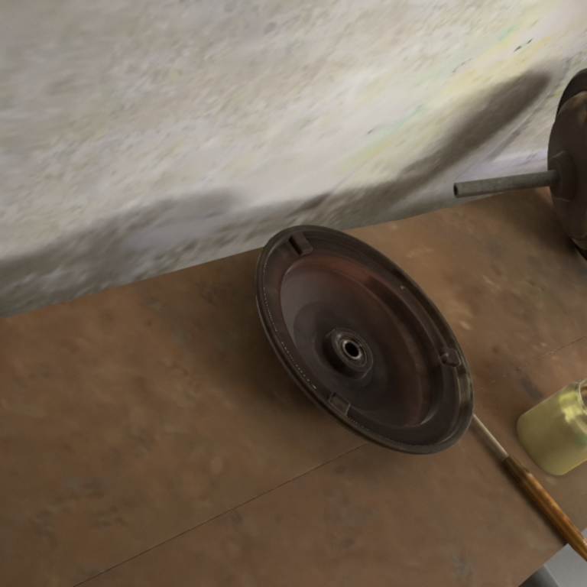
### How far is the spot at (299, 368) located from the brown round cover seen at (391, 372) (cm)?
14.1

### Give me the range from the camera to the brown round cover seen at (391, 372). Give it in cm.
96.0

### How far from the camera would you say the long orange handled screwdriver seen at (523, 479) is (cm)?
98.5

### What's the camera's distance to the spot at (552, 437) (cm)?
101.8

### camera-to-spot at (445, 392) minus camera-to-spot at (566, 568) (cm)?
-44.0

